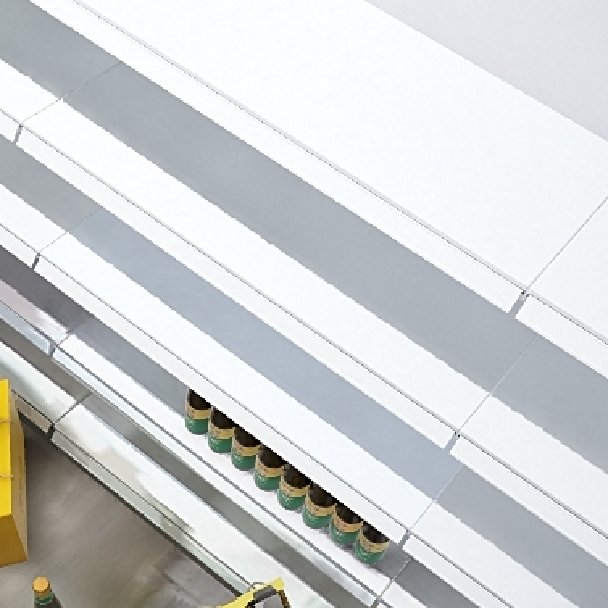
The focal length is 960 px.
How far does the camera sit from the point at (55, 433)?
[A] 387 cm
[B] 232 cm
[B] 232 cm

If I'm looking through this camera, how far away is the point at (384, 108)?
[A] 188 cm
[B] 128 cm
[B] 128 cm

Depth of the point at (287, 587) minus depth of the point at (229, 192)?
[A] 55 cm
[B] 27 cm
[A] 55 cm

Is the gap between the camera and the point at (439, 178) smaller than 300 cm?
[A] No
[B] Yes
[B] Yes

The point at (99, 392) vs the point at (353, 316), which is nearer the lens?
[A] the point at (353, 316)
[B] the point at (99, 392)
[A] the point at (353, 316)

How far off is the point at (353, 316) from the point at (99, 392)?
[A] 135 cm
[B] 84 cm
[B] 84 cm

